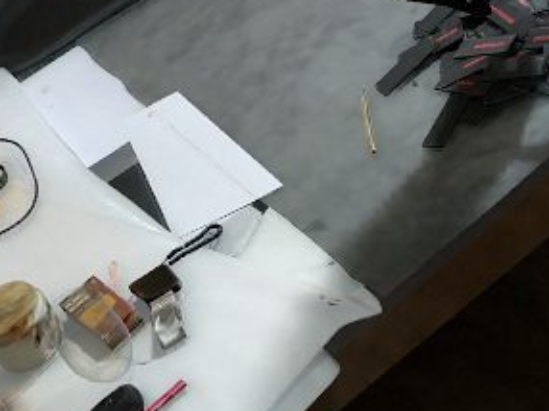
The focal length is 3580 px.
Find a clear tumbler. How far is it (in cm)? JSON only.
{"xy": [96, 350], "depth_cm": 301.9}
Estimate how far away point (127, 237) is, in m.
3.197
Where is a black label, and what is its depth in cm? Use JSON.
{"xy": [528, 66], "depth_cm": 313.3}
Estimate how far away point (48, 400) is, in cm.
308.5
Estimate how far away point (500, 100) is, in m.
3.131
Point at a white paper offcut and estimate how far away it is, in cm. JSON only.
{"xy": [189, 162], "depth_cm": 327.2}
